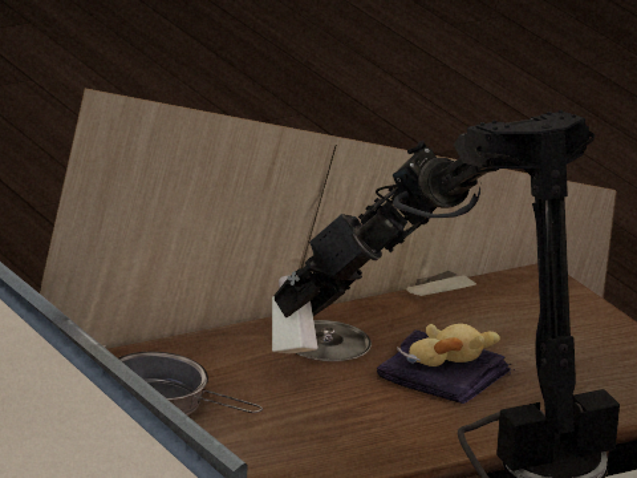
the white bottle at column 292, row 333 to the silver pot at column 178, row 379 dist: 0.14 metres
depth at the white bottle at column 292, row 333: 3.21 metres
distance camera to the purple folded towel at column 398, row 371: 3.32 metres
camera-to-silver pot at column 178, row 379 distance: 3.28 metres
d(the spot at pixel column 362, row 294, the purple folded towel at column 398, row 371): 0.19 metres
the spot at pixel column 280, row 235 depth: 3.40 metres
